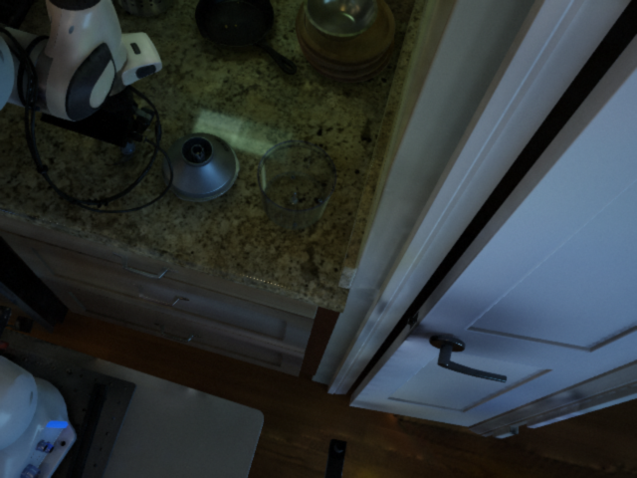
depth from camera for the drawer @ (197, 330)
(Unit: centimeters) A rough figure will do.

170 cm

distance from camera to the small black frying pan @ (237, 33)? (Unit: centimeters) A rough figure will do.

133 cm

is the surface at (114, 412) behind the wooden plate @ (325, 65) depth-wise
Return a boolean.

false

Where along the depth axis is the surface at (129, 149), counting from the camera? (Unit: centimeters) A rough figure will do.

119 cm

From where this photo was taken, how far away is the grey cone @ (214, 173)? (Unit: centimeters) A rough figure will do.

114 cm

